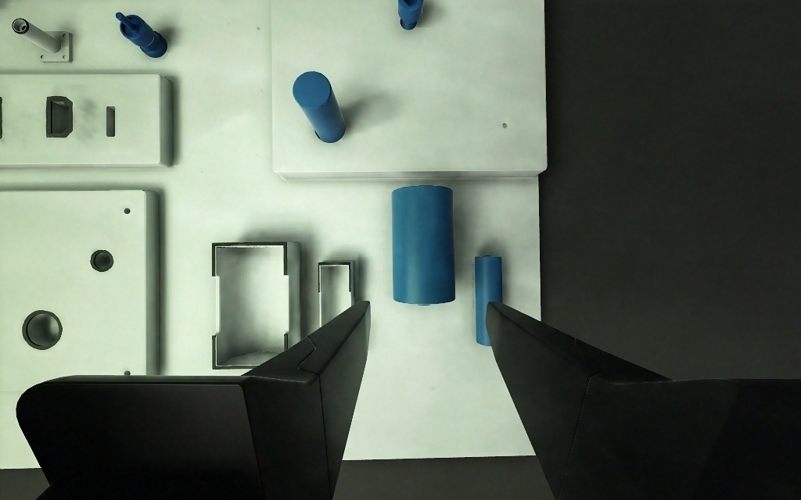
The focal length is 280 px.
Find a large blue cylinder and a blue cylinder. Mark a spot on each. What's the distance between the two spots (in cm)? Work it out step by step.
Large blue cylinder: pixel (414, 265), depth ~ 13.6 cm
Blue cylinder: pixel (329, 130), depth ~ 14.1 cm
Gap in the image plane ~ 7.9 cm
Depth gap = 14.1 - 13.6 = 0.5 cm
Straight-line distance = sqrt(gap in the image plane**2 + depth gap**2) = sqrt(7.9**2 + 0.5**2) = 7.9 cm
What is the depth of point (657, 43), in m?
0.179
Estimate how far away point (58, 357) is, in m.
0.156
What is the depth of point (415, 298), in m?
0.136
